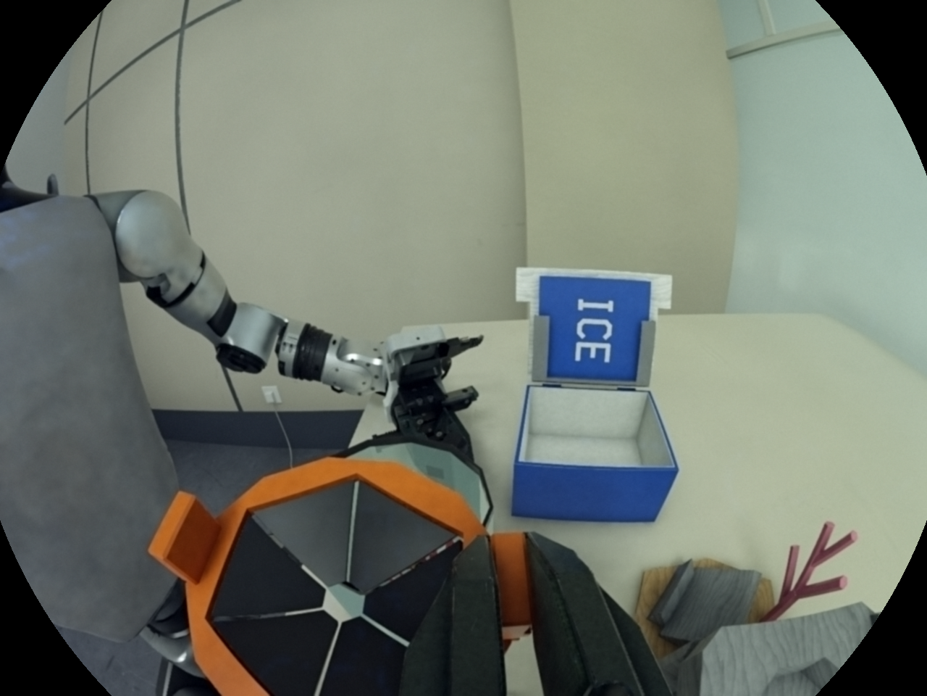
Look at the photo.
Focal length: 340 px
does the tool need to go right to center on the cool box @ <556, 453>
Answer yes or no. Yes
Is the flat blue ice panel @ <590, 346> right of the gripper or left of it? Right
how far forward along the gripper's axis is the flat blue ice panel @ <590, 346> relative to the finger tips 24.2 cm
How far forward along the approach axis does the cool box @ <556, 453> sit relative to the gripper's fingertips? 24.0 cm
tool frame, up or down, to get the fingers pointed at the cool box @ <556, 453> Down
